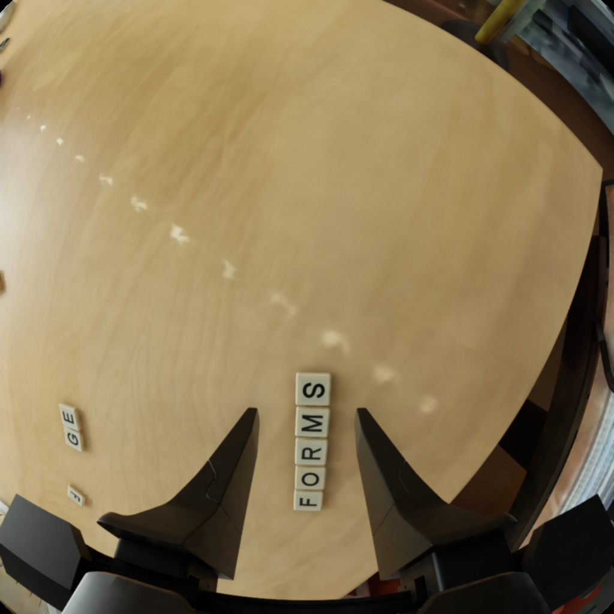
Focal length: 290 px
What's the straight distance from pixel 420,101 over to the letter tile at 309,500?
Options: 258 millimetres | 537 millimetres
258 millimetres
How far off is the letter tile at 309,500 from whoever took this picture?
Options: 26 millimetres | 48 millimetres | 88 millimetres | 162 millimetres
162 millimetres
what is distance of pixel 420,101 to the camera
Options: 136 millimetres | 294 millimetres
136 millimetres
Measure the straight-line distance from pixel 586,157 to pixel 108,240.
Options: 356 millimetres | 187 millimetres
356 millimetres
Need depth of pixel 586,157 from the camera.
Options: 137 millimetres | 297 millimetres
137 millimetres
From where this photo was taken, how far away is pixel 276,204?
Options: 297 millimetres | 144 millimetres
144 millimetres
